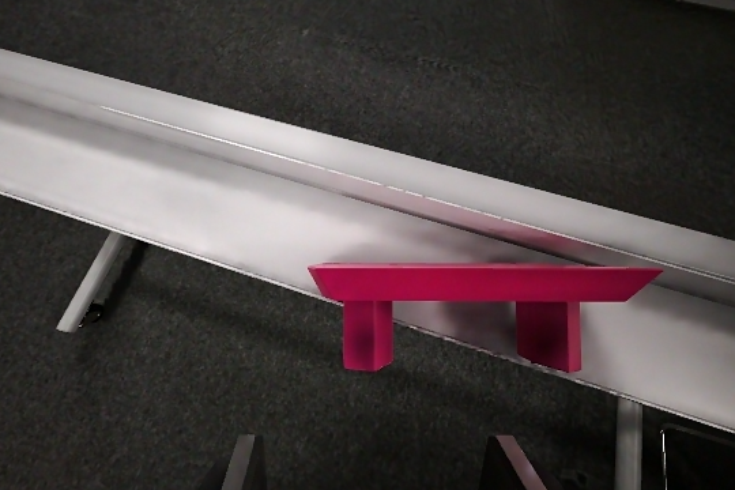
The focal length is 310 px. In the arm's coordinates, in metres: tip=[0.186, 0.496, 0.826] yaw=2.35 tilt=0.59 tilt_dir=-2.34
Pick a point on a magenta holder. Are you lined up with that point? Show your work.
Magenta holder: at (557, 290)
Where the gripper would land: (340, 361)
Error right in the picture ≈ 0.082 m
Error up in the picture ≈ 0.055 m
Picture right, in the arm's axes = (cos(yaw), sin(yaw)) = (cos(2.35), sin(2.35)) = (-0.703, 0.711)
Picture up, in the arm's axes = (-sin(yaw), cos(yaw)) = (-0.711, -0.703)
Move = error right * picture right + error up * picture up = 0.082 * (-0.703, 0.711) + 0.055 * (-0.711, -0.703) = (-0.097, 0.020) m
Goal = tip + move = (0.186, 0.496) + (-0.097, 0.020) = (0.089, 0.516) m
Length of the move = sqrt((-0.097)^2 + 0.020^2) = 0.099 m
Lined up (within 0.02 m)? 0.099 >= 0.02, so no
